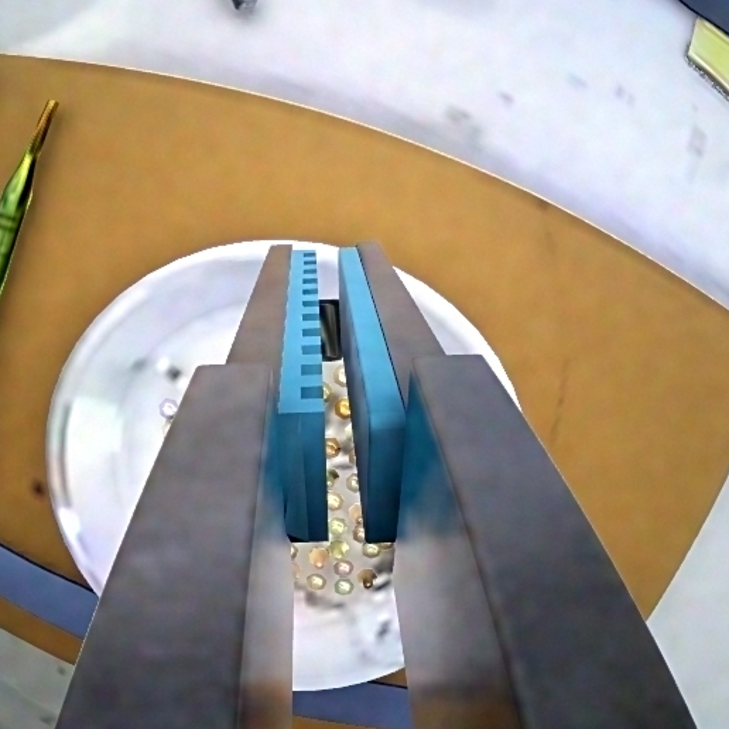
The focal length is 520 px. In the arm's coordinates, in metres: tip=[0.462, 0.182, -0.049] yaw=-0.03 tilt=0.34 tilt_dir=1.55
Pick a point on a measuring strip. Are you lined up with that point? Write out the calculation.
Measuring strip: at (718, 48)
Going straight down, the gripper lands at: (323, 288)
Gap right in the image: about 0.145 m
Gap up in the image: about 0.088 m
Image right, in the arm's axes = (cos(yaw), sin(yaw)) = (cos(-0.03), sin(-0.03)) = (1.000, -0.030)
Image up, in the arm's axes = (-sin(yaw), cos(yaw)) = (0.030, 1.000)
Move = gap right * image right + gap up * image up = 0.145 * (1.000, -0.030) + 0.088 * (0.030, 1.000) = (0.148, 0.084) m
Goal = tip + move = (0.462, 0.182) + (0.148, 0.084) = (0.610, 0.266) m
Length of the move = sqrt(0.148^2 + 0.084^2) = 0.170 m
Lined up (within 0.02 m)? 0.170 >= 0.02, so no
